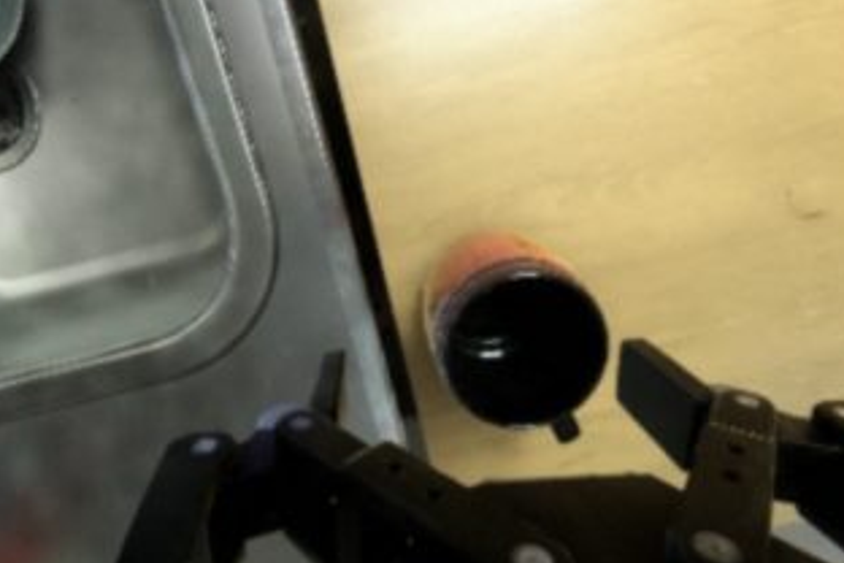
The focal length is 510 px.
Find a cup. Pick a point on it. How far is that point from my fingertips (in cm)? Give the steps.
Where the fingertips would meet: at (478, 358), depth ≈ 17.1 cm
Cup: at (523, 345), depth ≈ 35.3 cm
Ahead = object depth - fingertip depth = 35.3 - 17.1 = 18.2 cm
Right of the fingertips ≈ 5.8 cm
Down from the fingertips ≈ 2.3 cm
Straight-line distance = sqrt(ahead^2 + right^2 + down^2) = sqrt(18.2^2 + 5.8^2 + 2.3^2) = 19.2 cm
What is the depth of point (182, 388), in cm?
36.5
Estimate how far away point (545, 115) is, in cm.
32.9
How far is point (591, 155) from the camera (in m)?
0.338
